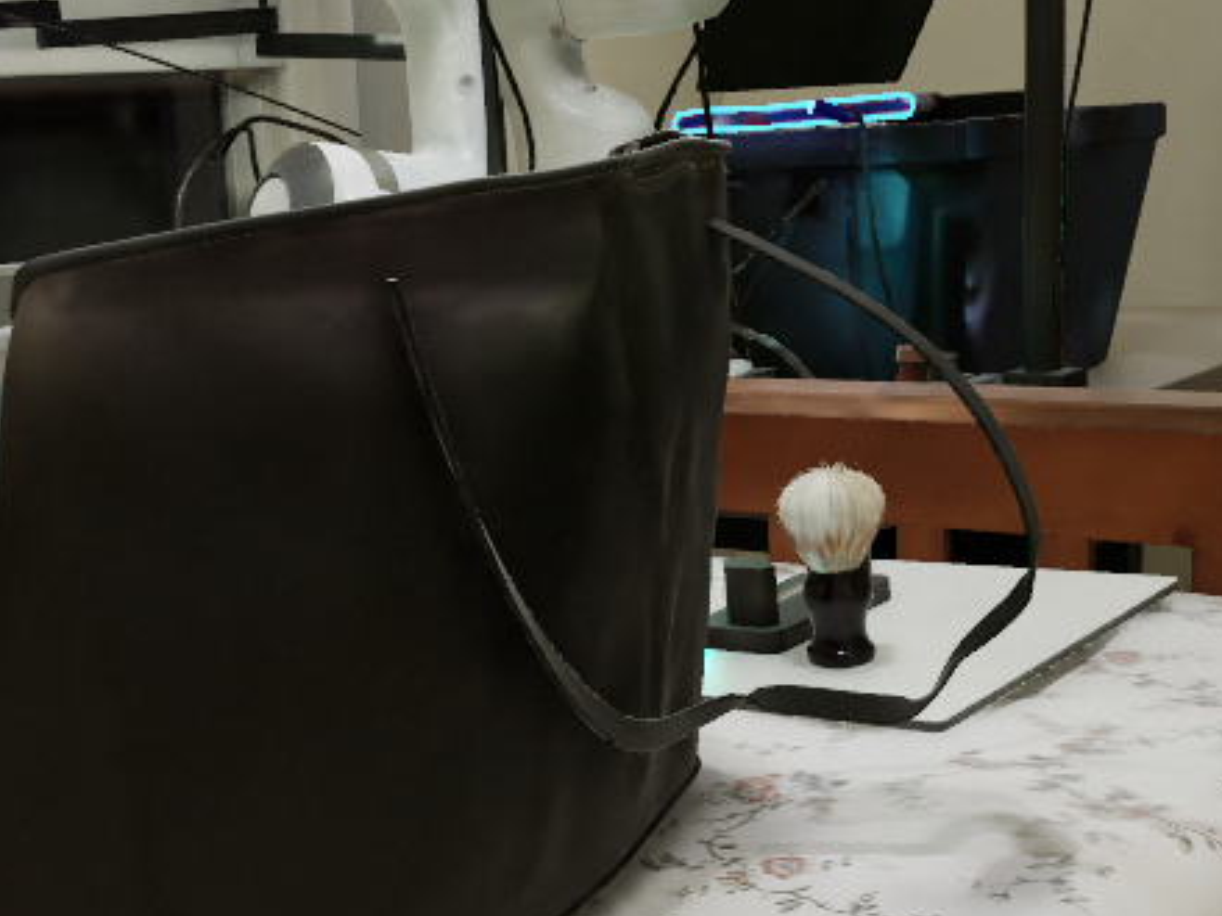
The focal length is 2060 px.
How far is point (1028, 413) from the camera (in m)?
1.315
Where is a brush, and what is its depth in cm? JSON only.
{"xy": [819, 533], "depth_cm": 108.9}
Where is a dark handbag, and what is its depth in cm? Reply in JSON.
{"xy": [304, 644], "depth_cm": 66.0}
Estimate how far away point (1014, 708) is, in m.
1.044
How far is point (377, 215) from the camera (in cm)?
68.1
